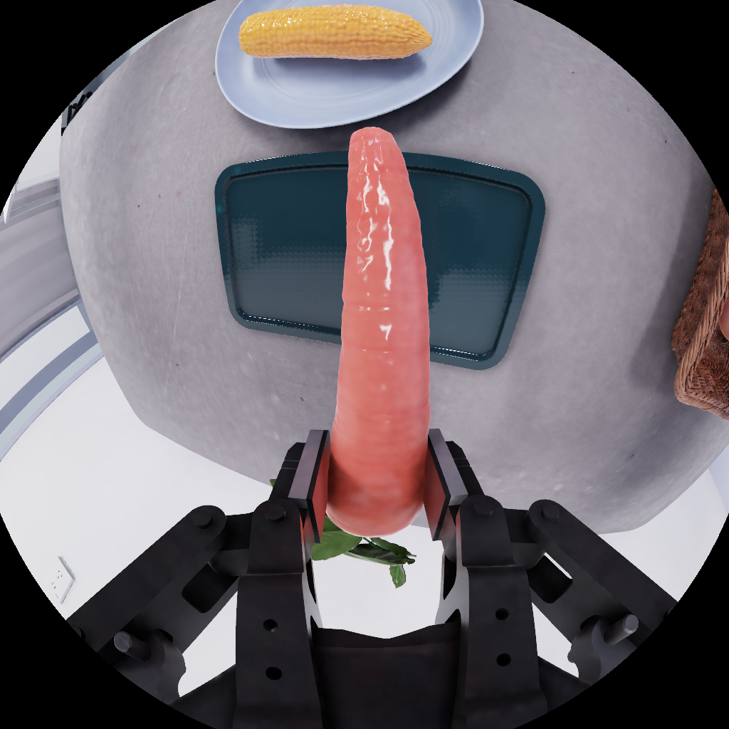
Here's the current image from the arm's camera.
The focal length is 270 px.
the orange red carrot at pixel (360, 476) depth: 7.7 centimetres.
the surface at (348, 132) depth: 14.5 centimetres.
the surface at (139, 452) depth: 50.9 centimetres.
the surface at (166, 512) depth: 40.5 centimetres.
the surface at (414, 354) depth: 7.0 centimetres.
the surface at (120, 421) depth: 57.5 centimetres.
